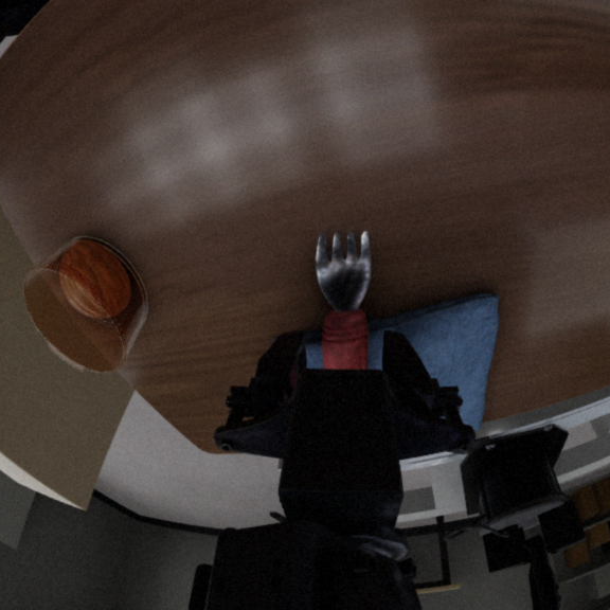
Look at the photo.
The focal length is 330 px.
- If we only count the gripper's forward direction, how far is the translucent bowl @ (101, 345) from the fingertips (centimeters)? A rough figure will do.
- 1 centimeter.
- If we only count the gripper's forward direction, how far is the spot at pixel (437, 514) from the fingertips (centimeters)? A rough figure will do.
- 9 centimeters.
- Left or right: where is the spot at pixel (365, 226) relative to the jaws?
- It's right for the spot at pixel (365, 226).
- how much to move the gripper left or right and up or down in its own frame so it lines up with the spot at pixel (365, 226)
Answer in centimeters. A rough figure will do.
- Move 1 centimeter to the right and 6 centimeters up.
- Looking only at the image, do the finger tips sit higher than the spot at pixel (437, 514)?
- Yes.
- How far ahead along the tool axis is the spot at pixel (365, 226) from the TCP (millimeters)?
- Approx. 15 millimeters.
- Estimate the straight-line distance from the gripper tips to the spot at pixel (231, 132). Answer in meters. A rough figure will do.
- Estimated at 0.12 meters.
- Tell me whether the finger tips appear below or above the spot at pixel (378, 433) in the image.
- The finger tips appear above the spot at pixel (378, 433) in the image.
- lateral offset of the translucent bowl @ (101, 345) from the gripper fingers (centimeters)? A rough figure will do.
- 17 centimeters to the left, roughly.
